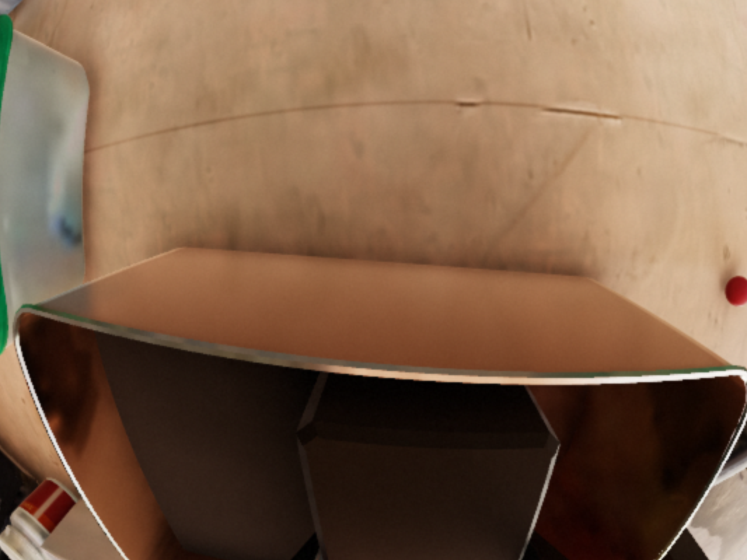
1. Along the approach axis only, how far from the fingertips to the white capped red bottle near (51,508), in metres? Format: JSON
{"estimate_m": 0.067}
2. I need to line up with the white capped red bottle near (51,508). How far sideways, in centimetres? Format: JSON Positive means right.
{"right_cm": -27.2}
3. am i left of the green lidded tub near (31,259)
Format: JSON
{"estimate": false}
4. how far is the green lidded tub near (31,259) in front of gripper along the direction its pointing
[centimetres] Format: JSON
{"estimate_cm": 2.1}
